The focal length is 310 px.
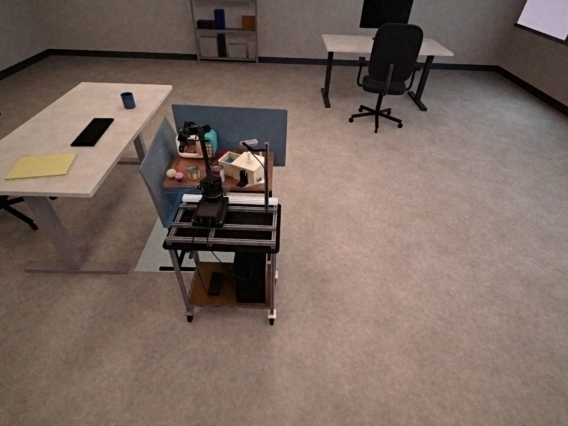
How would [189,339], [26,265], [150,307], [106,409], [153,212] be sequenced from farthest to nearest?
[153,212], [26,265], [150,307], [189,339], [106,409]

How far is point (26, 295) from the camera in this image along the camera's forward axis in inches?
75.16

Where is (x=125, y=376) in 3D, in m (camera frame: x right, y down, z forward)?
(-0.798, 0.823, 1.581)

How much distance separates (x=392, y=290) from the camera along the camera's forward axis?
203.2 cm

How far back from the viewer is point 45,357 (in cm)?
163.9

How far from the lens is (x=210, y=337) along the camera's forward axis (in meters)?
1.752

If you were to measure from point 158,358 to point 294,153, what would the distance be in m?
2.275

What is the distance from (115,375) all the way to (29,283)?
926 millimetres

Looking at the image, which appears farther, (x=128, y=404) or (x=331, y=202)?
(x=331, y=202)

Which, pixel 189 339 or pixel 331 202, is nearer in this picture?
pixel 189 339

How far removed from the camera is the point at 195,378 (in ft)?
5.207

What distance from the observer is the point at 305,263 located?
2.174 meters

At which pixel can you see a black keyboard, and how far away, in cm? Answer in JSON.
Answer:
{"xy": [97, 127], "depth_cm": 200.6}

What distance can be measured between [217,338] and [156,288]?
542 millimetres

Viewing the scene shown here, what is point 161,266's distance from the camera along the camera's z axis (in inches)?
82.44

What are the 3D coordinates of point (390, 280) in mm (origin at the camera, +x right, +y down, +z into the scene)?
(706, 448, 2091)

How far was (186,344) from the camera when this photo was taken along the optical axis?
1719 millimetres

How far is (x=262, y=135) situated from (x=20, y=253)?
72.59 inches
